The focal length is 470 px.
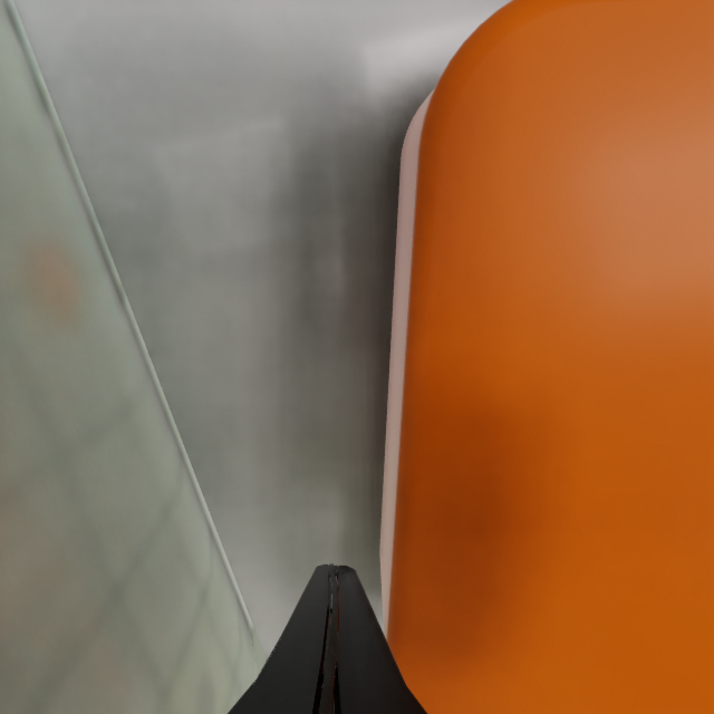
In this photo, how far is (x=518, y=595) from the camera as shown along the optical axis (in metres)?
0.100

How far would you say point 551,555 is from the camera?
0.310 ft

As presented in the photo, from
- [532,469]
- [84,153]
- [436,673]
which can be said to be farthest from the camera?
[84,153]

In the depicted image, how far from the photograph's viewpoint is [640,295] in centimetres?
7.5

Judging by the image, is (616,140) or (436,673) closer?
(616,140)

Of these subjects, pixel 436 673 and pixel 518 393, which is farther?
pixel 436 673

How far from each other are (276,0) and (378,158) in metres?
0.046

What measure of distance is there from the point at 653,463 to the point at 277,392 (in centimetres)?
11.1

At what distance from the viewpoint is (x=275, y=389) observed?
0.160 meters

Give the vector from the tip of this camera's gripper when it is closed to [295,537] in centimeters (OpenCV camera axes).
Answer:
(-1.9, 2.5, 9.4)

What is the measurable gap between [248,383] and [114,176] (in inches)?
2.89

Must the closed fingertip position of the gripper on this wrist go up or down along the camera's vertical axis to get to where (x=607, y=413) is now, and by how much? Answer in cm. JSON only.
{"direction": "up", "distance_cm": 3.5}

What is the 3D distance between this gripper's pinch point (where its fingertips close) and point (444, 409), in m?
0.041

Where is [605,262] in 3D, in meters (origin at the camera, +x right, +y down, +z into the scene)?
(0.039, -0.015, 0.075)

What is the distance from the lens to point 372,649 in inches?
2.41

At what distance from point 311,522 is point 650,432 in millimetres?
129

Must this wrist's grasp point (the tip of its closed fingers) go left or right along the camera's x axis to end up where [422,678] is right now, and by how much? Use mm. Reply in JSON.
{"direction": "right", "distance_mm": 21}

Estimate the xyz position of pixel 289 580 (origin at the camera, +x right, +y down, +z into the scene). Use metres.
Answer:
(-0.027, 0.090, 0.189)

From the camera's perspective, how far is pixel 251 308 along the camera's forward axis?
0.494 feet

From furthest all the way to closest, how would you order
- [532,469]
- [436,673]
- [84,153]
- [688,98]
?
[84,153]
[436,673]
[532,469]
[688,98]

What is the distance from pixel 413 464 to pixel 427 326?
29mm

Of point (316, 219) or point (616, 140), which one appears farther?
point (316, 219)

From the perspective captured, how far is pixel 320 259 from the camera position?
0.145 m

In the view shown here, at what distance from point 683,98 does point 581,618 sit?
9.6cm

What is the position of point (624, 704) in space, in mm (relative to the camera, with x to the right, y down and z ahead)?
(58, 76, 103)

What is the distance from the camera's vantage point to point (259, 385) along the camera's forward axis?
160mm

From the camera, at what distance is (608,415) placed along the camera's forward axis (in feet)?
0.271
